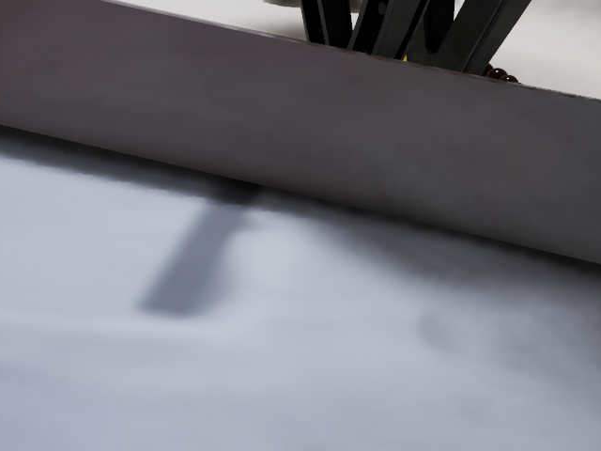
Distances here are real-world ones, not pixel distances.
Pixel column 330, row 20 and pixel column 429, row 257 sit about seven centimetres from each other.
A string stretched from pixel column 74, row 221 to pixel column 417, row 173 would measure seven centimetres.
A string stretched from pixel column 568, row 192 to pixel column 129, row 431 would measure twelve centimetres.
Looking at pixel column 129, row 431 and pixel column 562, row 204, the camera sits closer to pixel column 129, row 431.
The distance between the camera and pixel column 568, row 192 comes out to forty-six centimetres.
